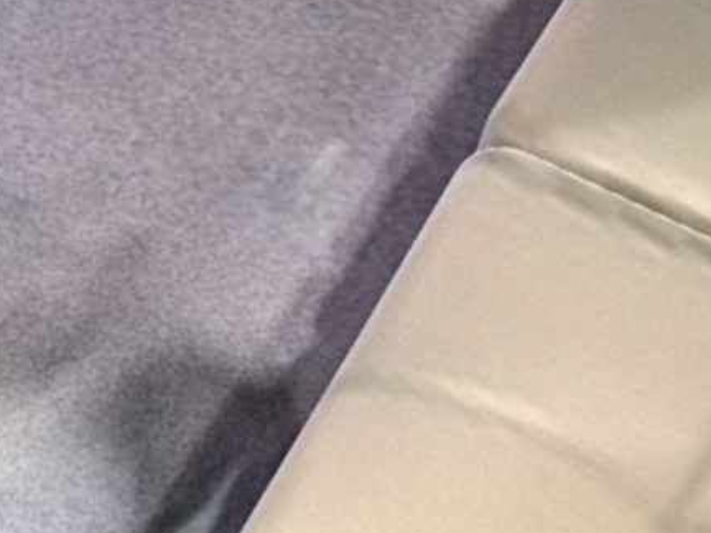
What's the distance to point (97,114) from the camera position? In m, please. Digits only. 2.51
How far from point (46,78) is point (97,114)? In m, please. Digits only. 0.07
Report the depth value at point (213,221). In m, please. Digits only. 2.44
